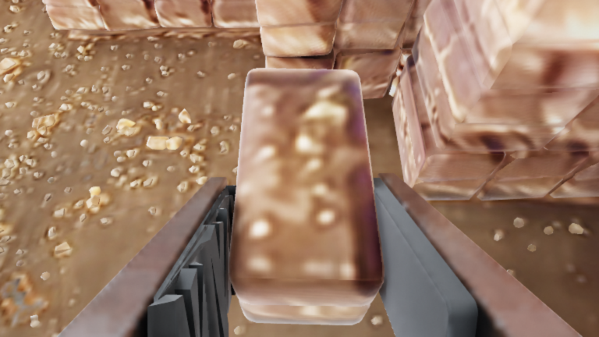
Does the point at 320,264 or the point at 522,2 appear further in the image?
the point at 522,2

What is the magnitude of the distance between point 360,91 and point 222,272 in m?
0.053

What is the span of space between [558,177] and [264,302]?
0.135 m

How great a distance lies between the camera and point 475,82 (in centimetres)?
11.0

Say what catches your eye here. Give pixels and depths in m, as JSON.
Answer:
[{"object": "brown block", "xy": [287, 199], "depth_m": 0.072}]

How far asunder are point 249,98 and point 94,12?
16.4 cm

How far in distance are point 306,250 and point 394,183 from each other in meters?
0.024

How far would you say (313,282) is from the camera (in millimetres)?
65

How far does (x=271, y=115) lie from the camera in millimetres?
83

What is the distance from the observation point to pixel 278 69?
0.301 feet

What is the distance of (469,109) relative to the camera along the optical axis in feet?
0.374

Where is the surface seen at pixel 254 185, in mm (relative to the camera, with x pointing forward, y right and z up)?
(74, -9, -3)

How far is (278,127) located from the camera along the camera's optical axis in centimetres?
8.2

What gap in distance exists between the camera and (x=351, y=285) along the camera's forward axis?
0.215 feet

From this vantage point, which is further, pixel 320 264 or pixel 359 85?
pixel 359 85

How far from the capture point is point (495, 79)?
10.4 cm

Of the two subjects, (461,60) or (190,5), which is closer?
(461,60)

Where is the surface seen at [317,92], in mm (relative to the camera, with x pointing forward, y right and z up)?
(87, 4, 18)
